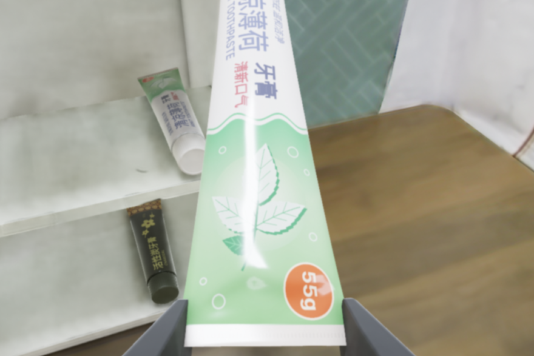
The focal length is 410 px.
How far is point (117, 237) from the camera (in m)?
0.468
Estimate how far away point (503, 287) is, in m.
0.440
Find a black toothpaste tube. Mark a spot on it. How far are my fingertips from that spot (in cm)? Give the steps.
Where the fingertips would meet: pixel (265, 317), depth: about 10.6 cm
Black toothpaste tube: pixel (153, 236), depth: about 43.9 cm
Ahead = object depth - fingertip depth = 43.9 - 10.6 = 33.3 cm
Right of the fingertips: about -11.2 cm
Down from the fingertips: about 2.1 cm
Distance = sqrt(ahead^2 + right^2 + down^2) = sqrt(33.3^2 + (-11.2)^2 + 2.1^2) = 35.2 cm
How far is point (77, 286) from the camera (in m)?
0.419
